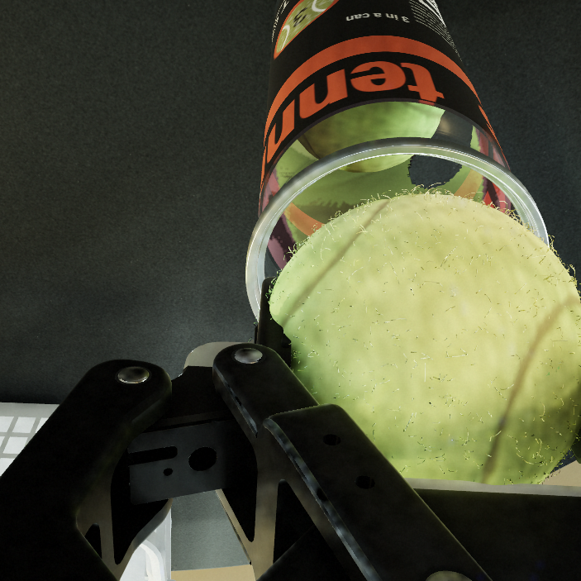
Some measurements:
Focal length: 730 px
The distance between the camera and the green ball near [434, 335] comes out to 122 mm.
From the lens, pixel [254, 1] is about 355 mm away.
Pixel [519, 531] sits 92 mm from the camera.
